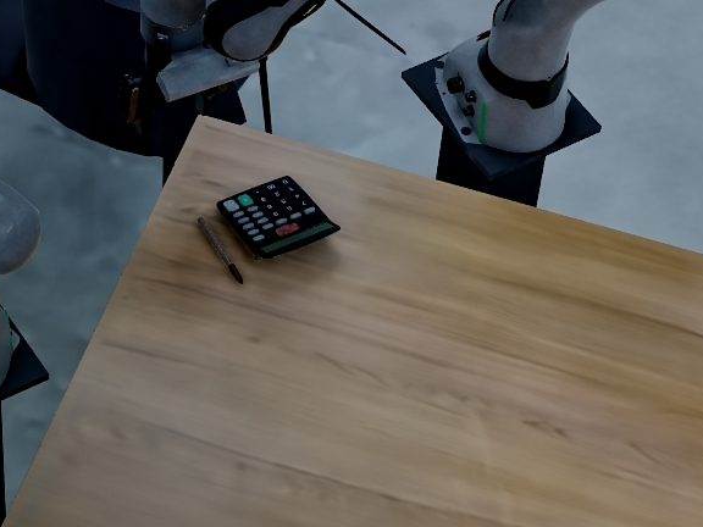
* **the pen @ (x=203, y=223) distance from viewpoint:** 3.89 metres.
* **estimated depth of the black calculator @ (x=263, y=231):** 3.86 metres.
* **the spot at (x=535, y=92) range from camera:** 3.93 metres.
* **depth to the spot at (x=645, y=222):** 4.97 metres.
* **the pen @ (x=203, y=223)–the black calculator @ (x=263, y=231) distance:** 0.09 metres.
